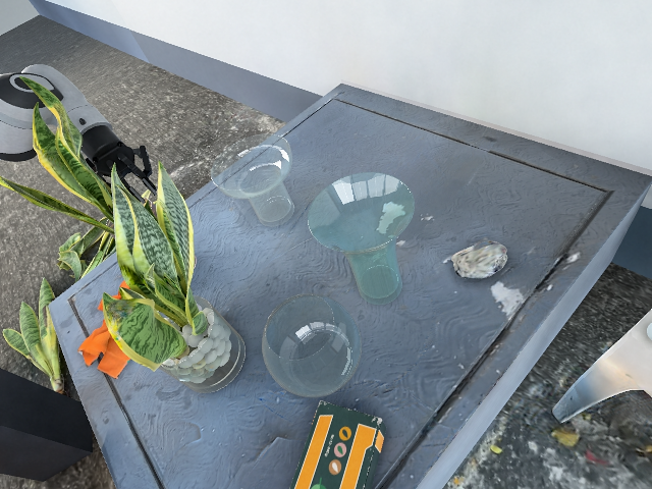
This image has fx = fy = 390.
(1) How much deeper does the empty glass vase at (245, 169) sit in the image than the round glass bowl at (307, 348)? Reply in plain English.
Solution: Estimated 201 mm.
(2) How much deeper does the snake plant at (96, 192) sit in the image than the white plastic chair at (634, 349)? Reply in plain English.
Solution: Estimated 243 mm.
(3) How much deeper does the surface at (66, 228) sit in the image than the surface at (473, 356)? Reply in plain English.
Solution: Estimated 1119 mm.
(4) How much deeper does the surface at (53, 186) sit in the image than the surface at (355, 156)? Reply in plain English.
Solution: Estimated 1001 mm.
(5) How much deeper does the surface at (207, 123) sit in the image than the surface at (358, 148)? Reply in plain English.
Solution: Estimated 959 mm.
